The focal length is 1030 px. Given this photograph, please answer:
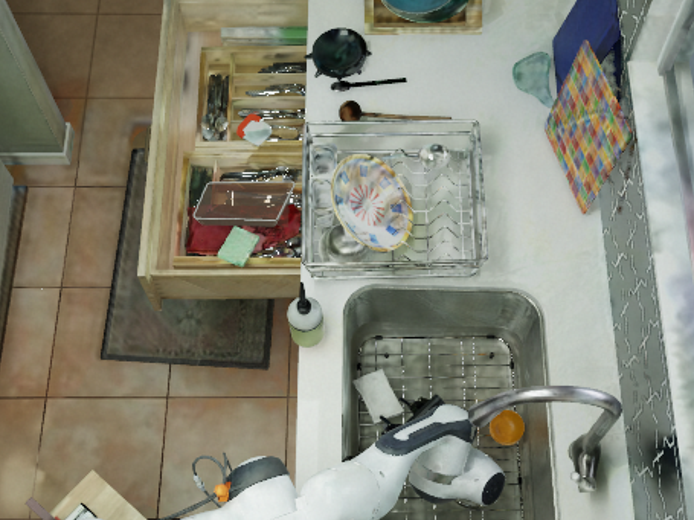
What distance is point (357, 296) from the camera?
2189 mm

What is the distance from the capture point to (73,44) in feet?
11.686

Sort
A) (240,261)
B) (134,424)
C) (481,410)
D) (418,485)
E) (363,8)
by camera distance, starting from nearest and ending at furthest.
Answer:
(481,410) → (418,485) → (240,261) → (363,8) → (134,424)

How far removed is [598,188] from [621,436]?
51.1 centimetres

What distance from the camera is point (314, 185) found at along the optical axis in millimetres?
2138

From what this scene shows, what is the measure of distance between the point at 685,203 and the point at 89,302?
1939 millimetres

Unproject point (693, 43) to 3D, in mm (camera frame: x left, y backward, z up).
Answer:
(-657, -1924, 411)

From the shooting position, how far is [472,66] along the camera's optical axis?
2389 millimetres

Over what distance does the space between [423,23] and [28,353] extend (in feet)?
5.098

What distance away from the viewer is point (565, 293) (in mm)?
2142

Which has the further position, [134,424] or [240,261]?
[134,424]

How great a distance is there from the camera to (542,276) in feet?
7.085

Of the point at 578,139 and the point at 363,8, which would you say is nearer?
the point at 578,139

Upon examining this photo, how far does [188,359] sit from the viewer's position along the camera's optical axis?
10.063 feet

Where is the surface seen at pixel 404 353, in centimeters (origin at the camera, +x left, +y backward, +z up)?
(-13.3, -234.5, -21.3)

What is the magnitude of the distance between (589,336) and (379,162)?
0.573m

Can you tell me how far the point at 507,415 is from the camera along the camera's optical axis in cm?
224.8
